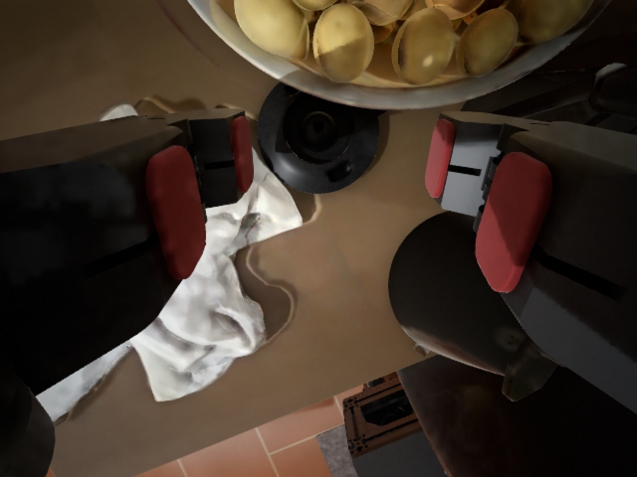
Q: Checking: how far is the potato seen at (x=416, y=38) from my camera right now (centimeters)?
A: around 15.9 cm
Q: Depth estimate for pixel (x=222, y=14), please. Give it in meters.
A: around 0.176 m
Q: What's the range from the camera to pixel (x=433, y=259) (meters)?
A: around 0.191 m
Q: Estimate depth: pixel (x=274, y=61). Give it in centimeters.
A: around 17.8 cm
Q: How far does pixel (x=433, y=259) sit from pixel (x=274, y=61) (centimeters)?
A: around 15.9 cm
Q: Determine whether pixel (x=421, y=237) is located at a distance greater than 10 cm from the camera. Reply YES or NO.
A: YES
